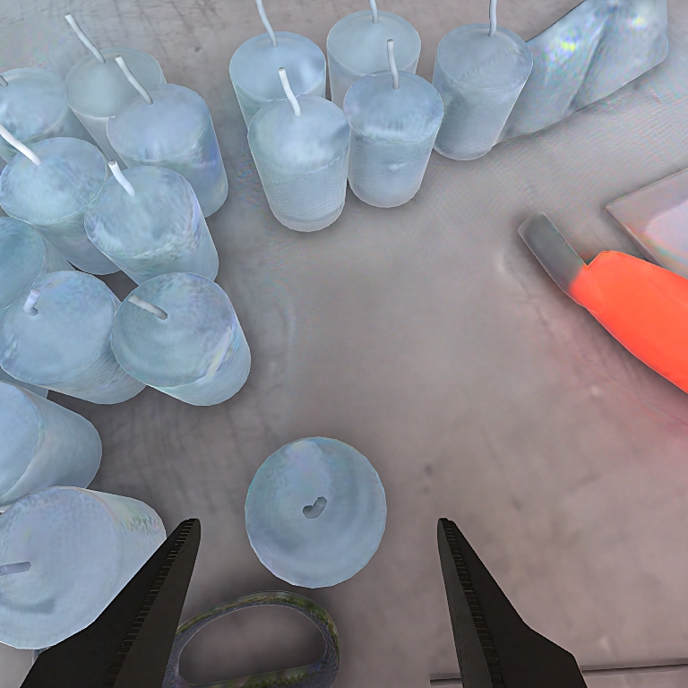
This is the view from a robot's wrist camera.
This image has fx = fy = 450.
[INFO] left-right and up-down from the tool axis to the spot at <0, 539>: 83 mm left and 13 mm down
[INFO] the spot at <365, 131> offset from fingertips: 14 mm right, 82 mm up and 105 mm forward
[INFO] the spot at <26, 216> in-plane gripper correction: 101 mm left and 56 mm up
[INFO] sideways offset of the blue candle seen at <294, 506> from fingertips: 7 mm left
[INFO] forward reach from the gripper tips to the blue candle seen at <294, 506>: 9 mm
